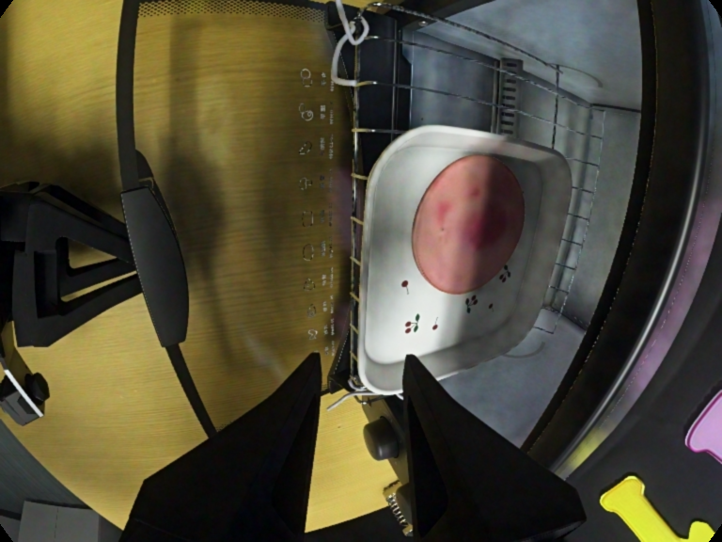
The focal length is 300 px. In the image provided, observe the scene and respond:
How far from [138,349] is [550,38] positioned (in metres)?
0.35

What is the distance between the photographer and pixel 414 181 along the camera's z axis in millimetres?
136

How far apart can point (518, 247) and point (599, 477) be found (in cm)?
71.2

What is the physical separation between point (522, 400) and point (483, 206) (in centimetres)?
15.6

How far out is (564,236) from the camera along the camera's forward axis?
282 millimetres

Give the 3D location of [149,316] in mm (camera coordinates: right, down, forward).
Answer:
(-159, 34, 188)

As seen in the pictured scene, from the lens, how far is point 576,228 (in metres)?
0.28

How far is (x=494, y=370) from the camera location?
0.768ft

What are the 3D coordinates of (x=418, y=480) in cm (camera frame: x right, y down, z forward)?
(1.8, 6.4, 7.7)

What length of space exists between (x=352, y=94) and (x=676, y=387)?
0.61 metres

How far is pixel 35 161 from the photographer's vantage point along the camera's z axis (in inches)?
4.25

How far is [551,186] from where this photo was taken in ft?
0.55

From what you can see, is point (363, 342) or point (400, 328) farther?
point (400, 328)

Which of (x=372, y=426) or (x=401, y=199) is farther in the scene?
(x=372, y=426)

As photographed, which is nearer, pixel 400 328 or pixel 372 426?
pixel 400 328

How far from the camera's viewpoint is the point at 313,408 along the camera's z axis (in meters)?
0.09

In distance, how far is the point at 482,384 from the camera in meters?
0.22
